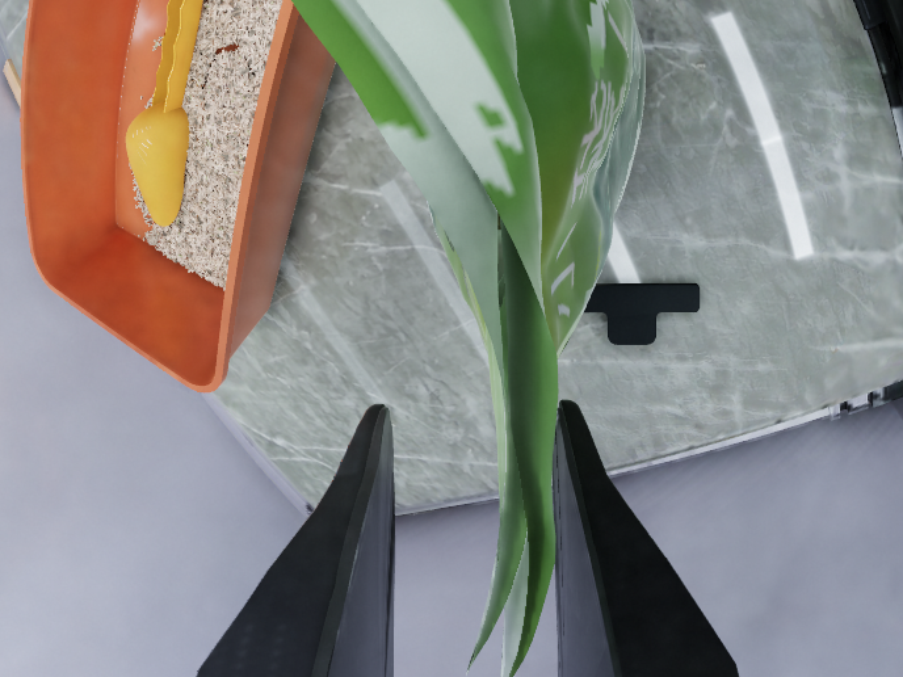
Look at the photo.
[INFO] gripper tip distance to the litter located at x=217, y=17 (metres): 0.37
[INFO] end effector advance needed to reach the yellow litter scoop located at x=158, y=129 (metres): 0.27
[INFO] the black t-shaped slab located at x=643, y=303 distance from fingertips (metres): 0.25
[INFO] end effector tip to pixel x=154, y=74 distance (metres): 0.44
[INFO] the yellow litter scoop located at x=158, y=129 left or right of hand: left
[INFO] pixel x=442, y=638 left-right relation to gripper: left
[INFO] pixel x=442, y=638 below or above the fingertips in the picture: below
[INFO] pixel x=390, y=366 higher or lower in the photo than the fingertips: higher
